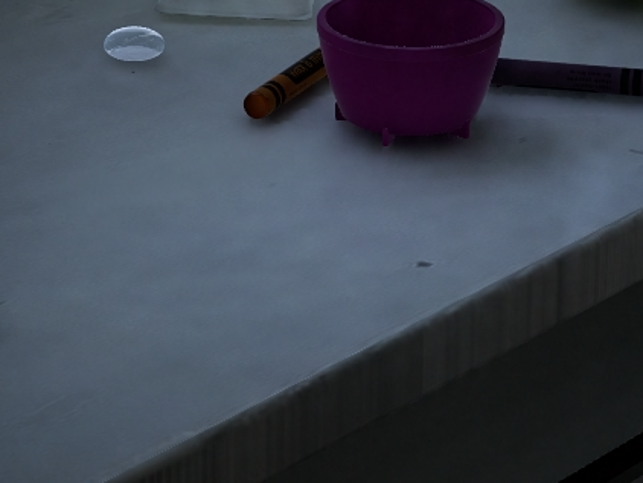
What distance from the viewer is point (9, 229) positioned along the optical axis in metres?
0.975

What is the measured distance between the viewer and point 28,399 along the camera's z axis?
871 mm

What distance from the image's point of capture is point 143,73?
1.096 meters

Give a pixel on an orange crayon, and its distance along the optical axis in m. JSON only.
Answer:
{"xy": [314, 66], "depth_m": 1.082}

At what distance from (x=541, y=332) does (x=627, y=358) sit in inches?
3.47

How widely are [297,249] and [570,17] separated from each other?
22.5 cm

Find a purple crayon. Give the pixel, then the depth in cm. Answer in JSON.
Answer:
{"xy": [572, 79], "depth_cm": 107.9}

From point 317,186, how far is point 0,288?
0.119 m

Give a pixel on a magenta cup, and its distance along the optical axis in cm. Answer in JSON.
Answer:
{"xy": [406, 67], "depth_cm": 101.8}

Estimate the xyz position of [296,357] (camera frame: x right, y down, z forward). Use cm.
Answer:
(-0.7, 3.2, 89.6)

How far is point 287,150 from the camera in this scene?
40.74 inches

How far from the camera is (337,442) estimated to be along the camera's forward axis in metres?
0.900

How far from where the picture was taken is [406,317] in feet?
3.020

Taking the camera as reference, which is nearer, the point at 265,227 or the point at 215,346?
the point at 215,346

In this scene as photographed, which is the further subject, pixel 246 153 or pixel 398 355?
pixel 246 153

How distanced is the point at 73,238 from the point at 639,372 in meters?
0.199

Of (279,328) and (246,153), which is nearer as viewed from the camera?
(279,328)

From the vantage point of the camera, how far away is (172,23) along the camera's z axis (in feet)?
3.746

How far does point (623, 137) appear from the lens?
3.435 feet

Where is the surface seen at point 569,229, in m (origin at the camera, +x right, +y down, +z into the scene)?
(0.074, -0.004, 0.979)
